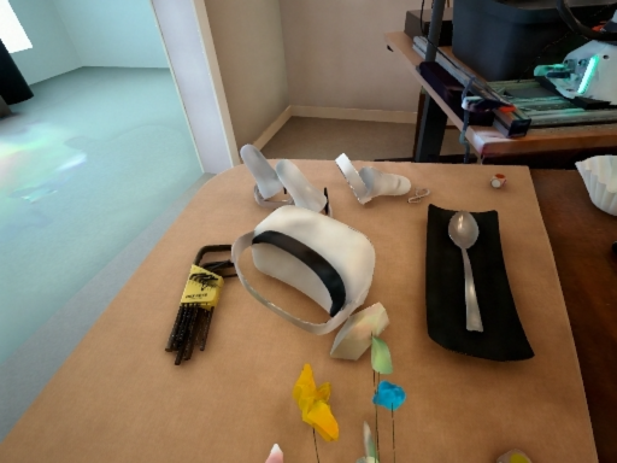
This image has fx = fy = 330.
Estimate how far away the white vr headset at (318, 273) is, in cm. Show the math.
Real span ≈ 17.8 cm
Edge pixels: (245, 233), (365, 299)
Span in the image = √((365 - 245)² + (299 - 233)²) = 137 px
Depth = focal length · real span / span in the image = 330 · 17.8 / 137 = 42.9 cm
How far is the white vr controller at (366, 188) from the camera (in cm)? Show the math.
Real span ≈ 6.5 cm
Edge pixels: (361, 203), (375, 167)
Span in the image = √((375 - 361)² + (203 - 167)²) = 39 px
Depth = focal length · real span / span in the image = 330 · 6.5 / 39 = 55.0 cm
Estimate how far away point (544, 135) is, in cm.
71.6
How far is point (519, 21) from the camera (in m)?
0.777
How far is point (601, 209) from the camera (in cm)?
55.9
